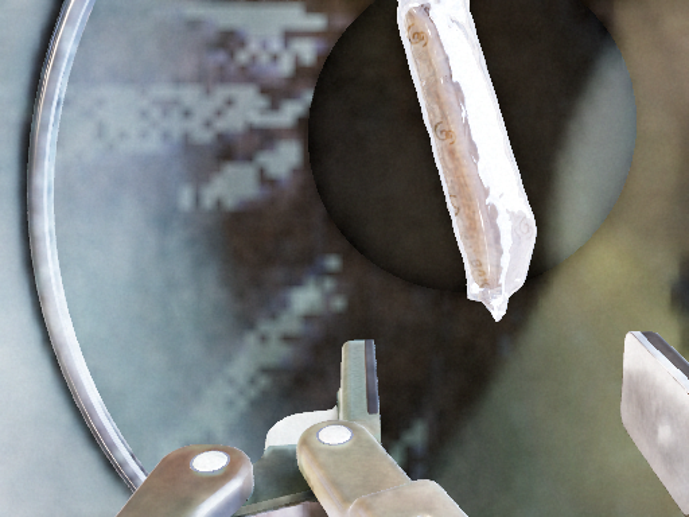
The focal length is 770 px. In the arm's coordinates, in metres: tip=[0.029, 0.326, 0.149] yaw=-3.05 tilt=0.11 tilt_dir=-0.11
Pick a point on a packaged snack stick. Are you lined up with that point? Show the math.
Packaged snack stick: pixel (438, 34)
Going straight down, the gripper lands at: (459, 190)
Error right in the image ≈ -0.010 m
Error up in the image ≈ 0.071 m
Image right, in the arm's axes = (cos(yaw), sin(yaw)) = (cos(-3.05), sin(-3.05)) = (-0.996, -0.091)
Image up, in the arm's axes = (-sin(yaw), cos(yaw)) = (0.091, -0.996)
Move = error right × image right + error up × image up = -0.010 × (-0.996, -0.091) + 0.071 × (0.091, -0.996) = (0.016, -0.070) m
Target = tip + move = (0.029, 0.326) + (0.016, -0.070) = (0.045, 0.256) m
Distance to move = √(0.016² + (-0.070)²) = 0.072 m
Lined up (within 0.02 m)? 0.072 ≥ 0.02, so no
